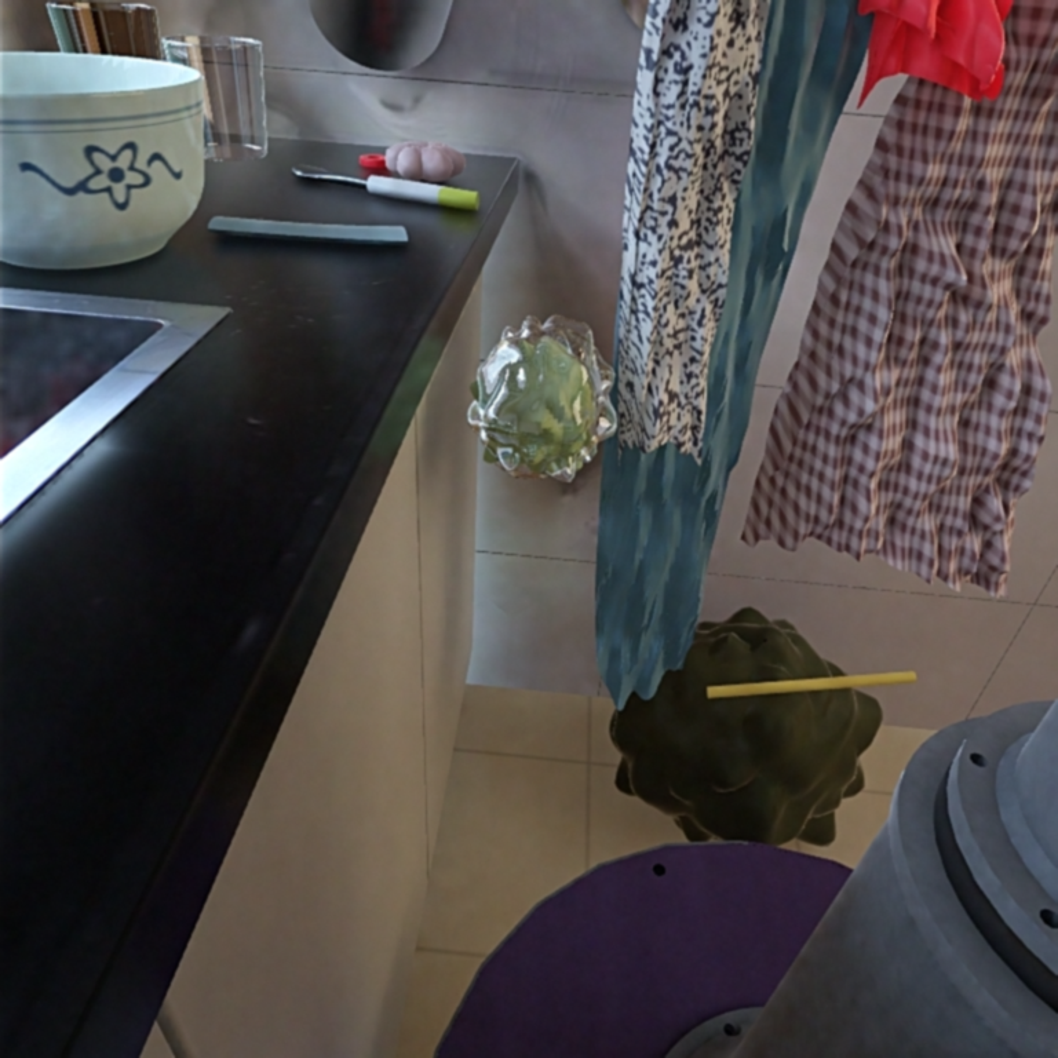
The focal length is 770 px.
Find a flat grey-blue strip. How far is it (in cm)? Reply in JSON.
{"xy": [274, 229], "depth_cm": 53.0}
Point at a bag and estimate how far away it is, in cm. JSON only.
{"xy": [539, 368], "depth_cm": 54.9}
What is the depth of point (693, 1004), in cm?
62.8
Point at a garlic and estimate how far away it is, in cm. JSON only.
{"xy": [416, 164], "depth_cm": 67.9}
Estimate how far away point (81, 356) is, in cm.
42.9
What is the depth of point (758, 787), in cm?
93.4
